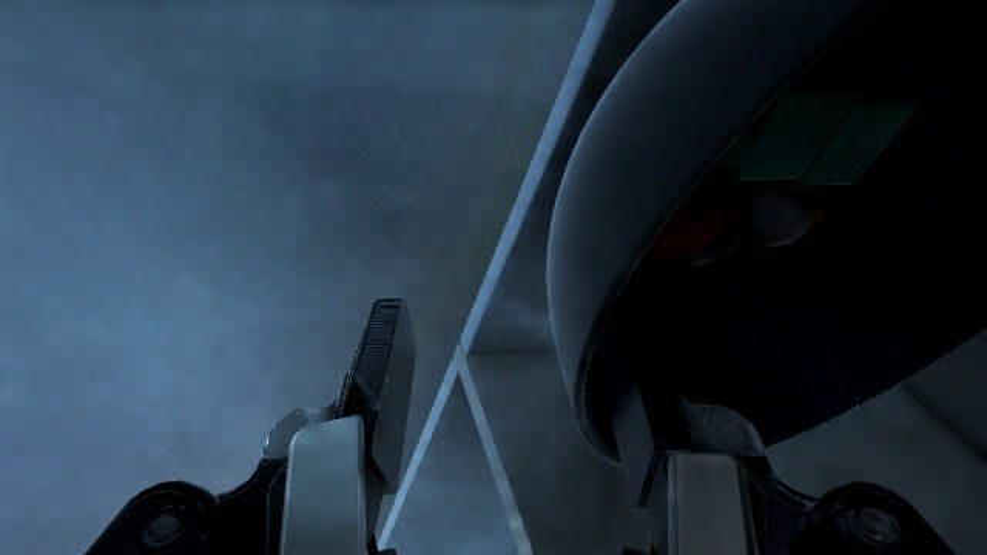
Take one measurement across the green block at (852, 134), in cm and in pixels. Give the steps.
Physical size ≈ 3.0 cm
Endpoints: (844, 184), (863, 78)
Size in pixels = sqrt((863 - 844)^2 + (184 - 78)^2) = 108 px
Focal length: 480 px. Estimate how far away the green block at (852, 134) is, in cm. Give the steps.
Distance = focal length * physical size / size in pixels = 480 * 3.0 / 108 = 13.3 cm
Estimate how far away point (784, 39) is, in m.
0.065
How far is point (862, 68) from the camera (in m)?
0.151
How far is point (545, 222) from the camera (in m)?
0.157
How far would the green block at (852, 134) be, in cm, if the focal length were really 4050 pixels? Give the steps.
Distance = focal length * physical size / size in pixels = 4050 * 3.0 / 108 = 112.5 cm
